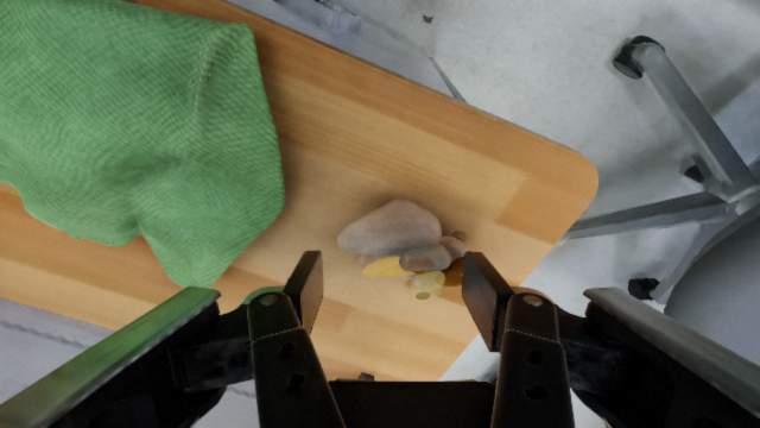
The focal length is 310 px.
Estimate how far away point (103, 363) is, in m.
0.058
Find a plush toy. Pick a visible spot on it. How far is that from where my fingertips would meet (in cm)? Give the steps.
Where the fingertips would meet: pixel (392, 267), depth ≈ 13.9 cm
Plush toy: pixel (419, 246), depth ≈ 14.1 cm
Forward = object depth − fingertip depth = 14.1 − 13.9 = 0.2 cm
Right of the fingertips ≈ 1.3 cm
Down from the fingertips ≈ -0.9 cm
Distance = √(forward² + right² + down²) = √(0.2² + 1.3² + (-0.9)²) = 1.6 cm
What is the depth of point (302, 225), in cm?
17.2
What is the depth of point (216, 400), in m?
0.084
